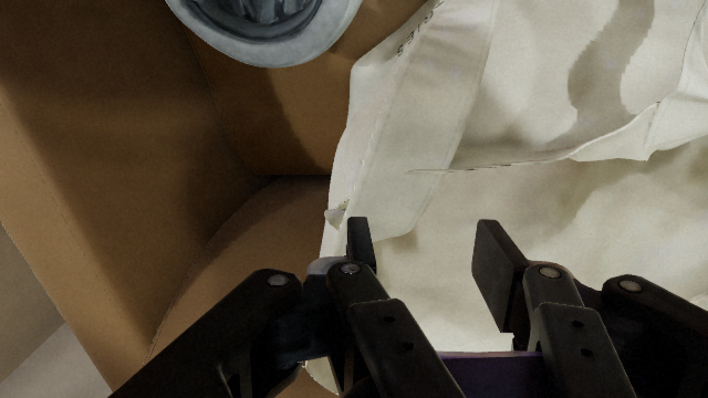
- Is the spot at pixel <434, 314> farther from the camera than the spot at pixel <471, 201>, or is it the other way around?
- The spot at pixel <471, 201>.
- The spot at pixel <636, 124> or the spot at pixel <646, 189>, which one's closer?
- The spot at pixel <636, 124>.
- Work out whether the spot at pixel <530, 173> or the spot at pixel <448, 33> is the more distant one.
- The spot at pixel <530, 173>.
